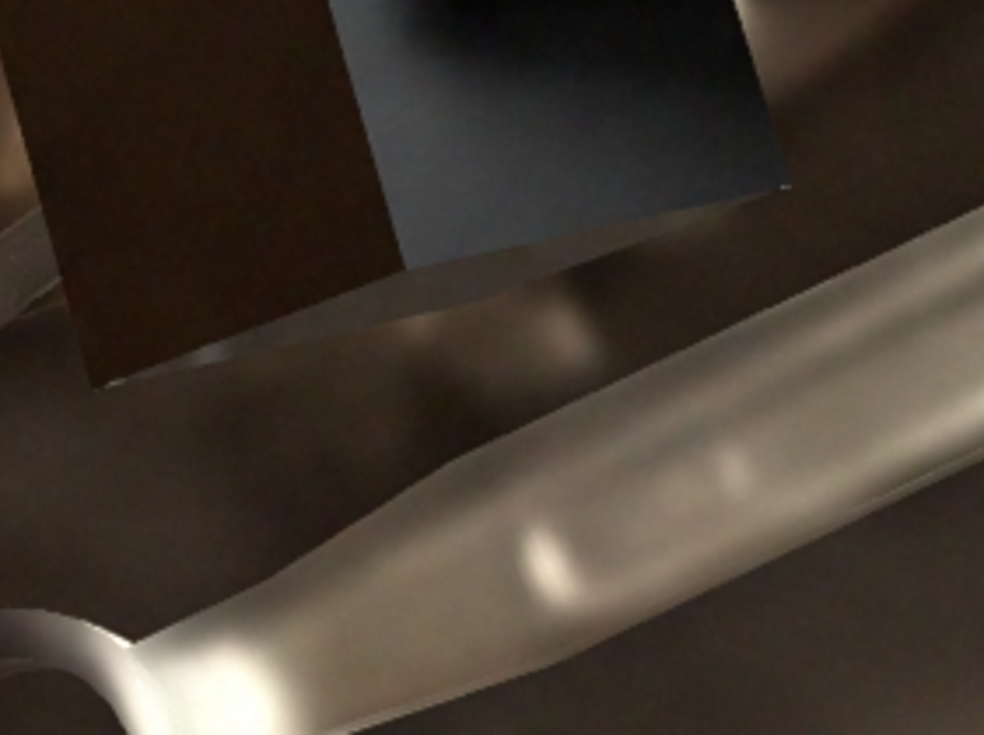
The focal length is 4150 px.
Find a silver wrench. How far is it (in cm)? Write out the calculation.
Pixel: (516, 544)
Edge pixels: (630, 377), (717, 587)
Span in pixels = sqrt((717 - 630)^2 + (587 - 377)^2) = 227 px
True span ≈ 1.7 cm
Distance = focal length * true span / span in pixels = 4150 * 1.7 / 227 = 31.1 cm
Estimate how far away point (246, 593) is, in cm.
30.8
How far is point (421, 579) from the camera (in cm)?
30.7
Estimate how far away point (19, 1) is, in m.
0.19
